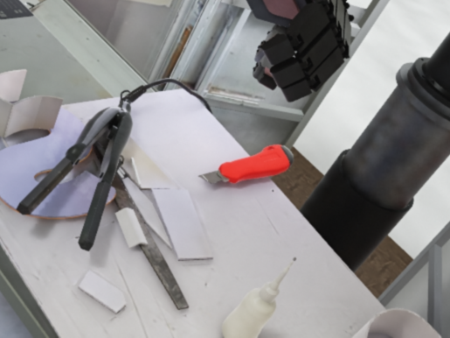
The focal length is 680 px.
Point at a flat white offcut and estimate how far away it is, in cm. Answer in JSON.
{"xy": [147, 176], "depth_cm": 87.1}
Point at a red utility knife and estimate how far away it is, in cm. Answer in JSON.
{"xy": [251, 167], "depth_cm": 95.4}
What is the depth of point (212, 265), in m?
0.810
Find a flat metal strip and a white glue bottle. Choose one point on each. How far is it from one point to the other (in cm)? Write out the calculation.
Flat metal strip: at (173, 289), depth ≈ 75.0 cm
White glue bottle: at (259, 310), depth ≈ 69.9 cm
Offset across the image ≈ 9.3 cm
Depth offset = 75.0 - 69.9 = 5.1 cm
Straight-line distance = √(offset across the image² + depth offset²) = √(9.3² + 5.1²) = 10.6 cm
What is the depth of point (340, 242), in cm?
131.2
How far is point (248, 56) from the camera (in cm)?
203.6
